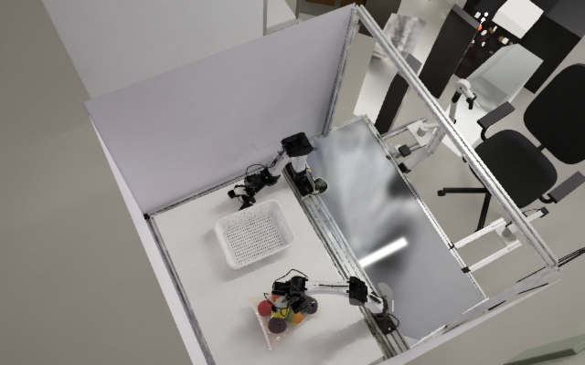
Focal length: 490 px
Ignore everything else; how wide is the white plastic basket? Tell me briefly.
Answer: 0.35 m wide.
